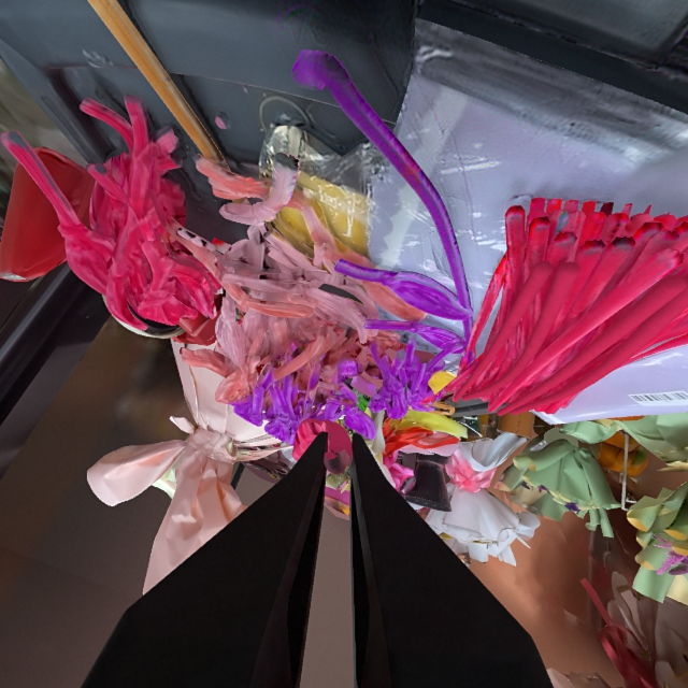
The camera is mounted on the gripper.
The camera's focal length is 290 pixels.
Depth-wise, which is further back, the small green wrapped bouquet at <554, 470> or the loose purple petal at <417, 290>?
small green wrapped bouquet
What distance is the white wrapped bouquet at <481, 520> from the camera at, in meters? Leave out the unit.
0.891
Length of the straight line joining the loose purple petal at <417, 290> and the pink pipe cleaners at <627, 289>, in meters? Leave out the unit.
0.127
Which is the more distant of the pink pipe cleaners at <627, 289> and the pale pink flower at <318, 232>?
pale pink flower
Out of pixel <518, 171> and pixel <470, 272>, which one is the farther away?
pixel <470, 272>
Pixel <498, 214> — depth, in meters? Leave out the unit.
0.140
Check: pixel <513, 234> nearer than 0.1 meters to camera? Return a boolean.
false
